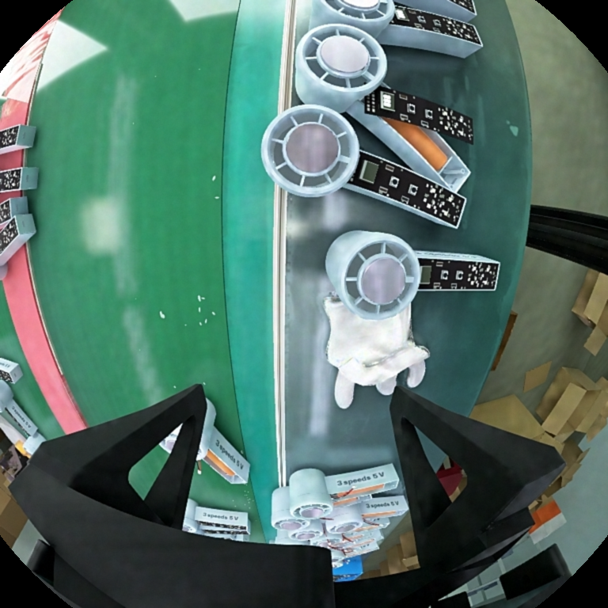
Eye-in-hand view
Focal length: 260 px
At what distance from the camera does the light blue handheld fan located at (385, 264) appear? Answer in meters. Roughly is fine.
roughly 0.15 m

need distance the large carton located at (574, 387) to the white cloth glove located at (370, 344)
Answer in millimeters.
roughly 1868 mm

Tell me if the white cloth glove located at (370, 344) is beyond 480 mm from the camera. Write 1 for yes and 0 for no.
0

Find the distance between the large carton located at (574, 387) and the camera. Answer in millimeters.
roughly 966 mm

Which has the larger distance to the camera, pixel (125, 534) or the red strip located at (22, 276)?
the red strip located at (22, 276)

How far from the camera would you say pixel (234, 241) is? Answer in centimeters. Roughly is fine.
roughly 21 cm

